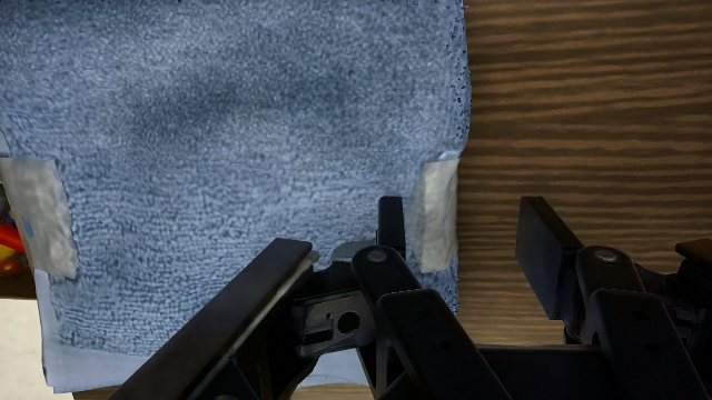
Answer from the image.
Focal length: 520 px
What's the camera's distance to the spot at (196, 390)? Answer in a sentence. The range from the camera to the spot at (196, 390) is 8.1 cm.
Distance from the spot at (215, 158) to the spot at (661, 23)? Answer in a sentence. The distance separating the spot at (661, 23) and the spot at (215, 158) is roughly 15.8 cm.
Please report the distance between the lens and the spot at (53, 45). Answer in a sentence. Along the camera's viewing axis, the spot at (53, 45) is 16.1 cm out.
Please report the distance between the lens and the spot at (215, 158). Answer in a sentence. From where the picture was taken, the spot at (215, 158) is about 16.9 cm away.
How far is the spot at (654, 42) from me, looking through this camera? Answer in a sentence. From the look of it, the spot at (654, 42) is 18.3 cm from the camera.
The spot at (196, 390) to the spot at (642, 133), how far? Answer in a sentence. The actual distance between the spot at (196, 390) and the spot at (642, 133) is close to 18.2 cm.
